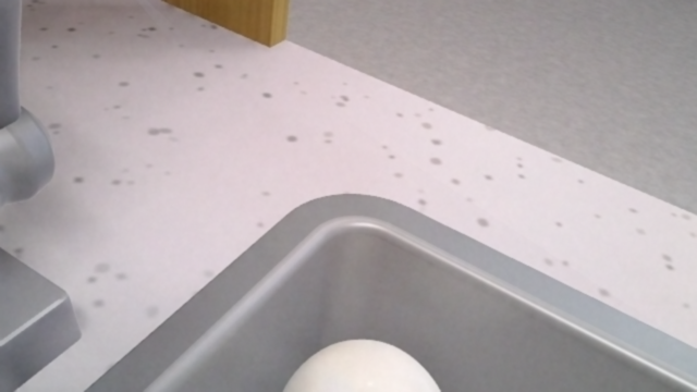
camera-nearest of point [265, 199] and point [427, 33]: Point [265, 199]
point [27, 239] ↔ point [261, 278] distance: 6.4 cm
farther of point [635, 100] and point [274, 58]: Point [635, 100]
depth of point [261, 278]: 17.4 cm
point [27, 239] distance from viewpoint: 17.6 cm
sensor-to-point [577, 283] distance: 19.4 cm
